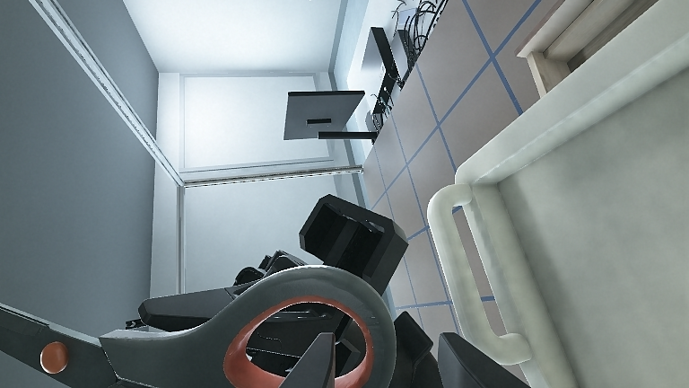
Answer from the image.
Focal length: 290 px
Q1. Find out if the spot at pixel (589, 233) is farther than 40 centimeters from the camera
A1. nope

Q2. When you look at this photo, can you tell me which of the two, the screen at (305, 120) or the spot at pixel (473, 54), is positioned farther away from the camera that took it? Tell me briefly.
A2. I think the screen at (305, 120).

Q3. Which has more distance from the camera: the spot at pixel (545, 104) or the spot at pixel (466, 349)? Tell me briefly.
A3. It's the spot at pixel (545, 104).

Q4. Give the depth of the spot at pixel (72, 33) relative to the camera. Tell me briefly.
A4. Maybe 62.4 centimeters.

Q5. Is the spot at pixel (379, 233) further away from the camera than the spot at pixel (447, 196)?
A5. nope

